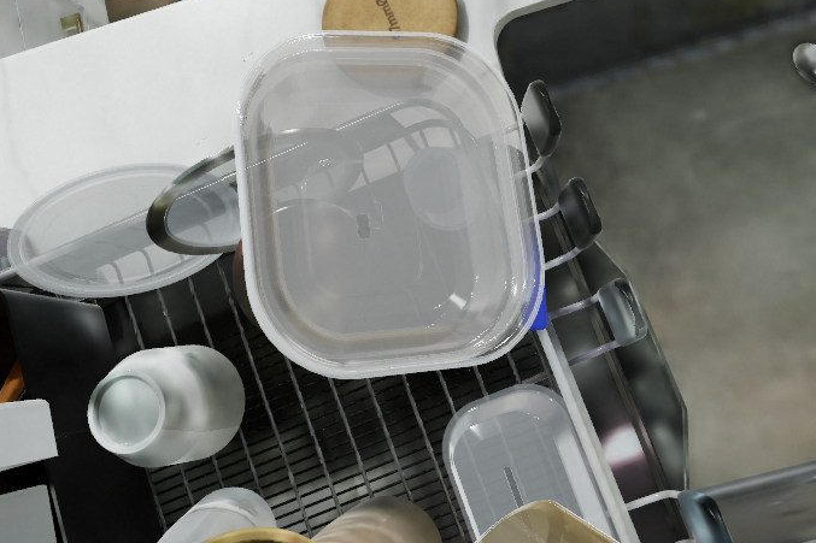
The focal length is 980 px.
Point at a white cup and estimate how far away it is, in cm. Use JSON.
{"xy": [198, 384], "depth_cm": 56.8}
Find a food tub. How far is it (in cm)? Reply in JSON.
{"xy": [344, 125], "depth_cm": 48.9}
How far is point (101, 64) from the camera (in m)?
0.743
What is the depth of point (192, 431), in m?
0.561
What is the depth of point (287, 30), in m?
0.724
